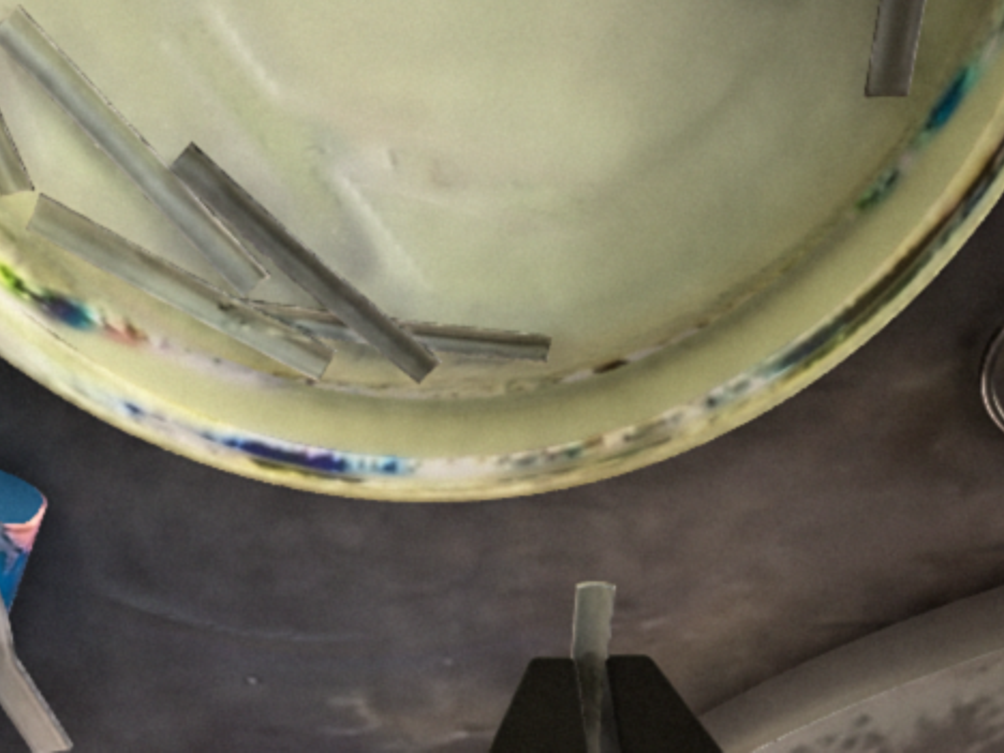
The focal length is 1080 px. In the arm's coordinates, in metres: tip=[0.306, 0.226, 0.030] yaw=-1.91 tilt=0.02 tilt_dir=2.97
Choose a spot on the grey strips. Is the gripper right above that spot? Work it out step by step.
Grey strips: pixel (515, 348)
Spot straight below the gripper: (558, 489)
Error right in the picture: about -0.006 m
Error up in the picture: about 0.020 m
Picture right, in the arm's axes = (cos(yaw), sin(yaw)) = (cos(-1.91), sin(-1.91)) = (-0.333, -0.943)
Picture up, in the arm's axes = (-sin(yaw), cos(yaw)) = (0.943, -0.333)
Move = error right * picture right + error up * picture up = -0.006 * (-0.333, -0.943) + 0.020 * (0.943, -0.333) = (0.021, -0.001) m
Target = tip + move = (0.306, 0.226) + (0.021, -0.001) = (0.327, 0.225) m
Length of the move = sqrt(0.021^2 + (-0.001)^2) = 0.021 m
Lined up (within 0.02 m)? 0.021 >= 0.02, so no
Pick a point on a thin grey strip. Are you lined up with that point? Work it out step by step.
Thin grey strip: pixel (213, 303)
Spot straight below the gripper: (558, 489)
Error right in the picture: about -0.037 m
Error up in the picture: about 0.026 m
Picture right, in the arm's axes = (cos(yaw), sin(yaw)) = (cos(-1.91), sin(-1.91)) = (-0.333, -0.943)
Picture up, in the arm's axes = (-sin(yaw), cos(yaw)) = (0.943, -0.333)
Move = error right * picture right + error up * picture up = -0.037 * (-0.333, -0.943) + 0.026 * (0.943, -0.333) = (0.037, 0.026) m
Target = tip + move = (0.306, 0.226) + (0.037, 0.026) = (0.343, 0.252) m
Length of the move = sqrt(0.037^2 + 0.026^2) = 0.045 m
Lined up (within 0.02 m)? 0.045 >= 0.02, so no
